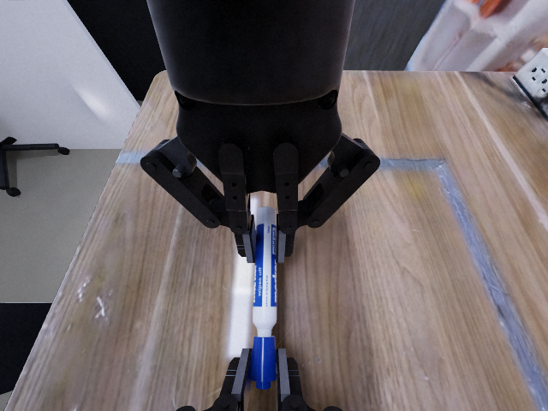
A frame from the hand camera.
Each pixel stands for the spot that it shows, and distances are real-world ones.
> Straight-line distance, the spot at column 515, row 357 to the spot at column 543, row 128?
347 millimeters.
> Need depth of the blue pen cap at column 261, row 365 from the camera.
130 millimeters.
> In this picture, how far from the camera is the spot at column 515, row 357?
185 millimeters.
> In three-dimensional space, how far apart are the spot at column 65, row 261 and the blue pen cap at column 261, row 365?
1484 millimeters.
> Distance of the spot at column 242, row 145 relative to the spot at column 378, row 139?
278 millimeters.
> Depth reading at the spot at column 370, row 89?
354 millimeters.
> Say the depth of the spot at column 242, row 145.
98 millimeters.
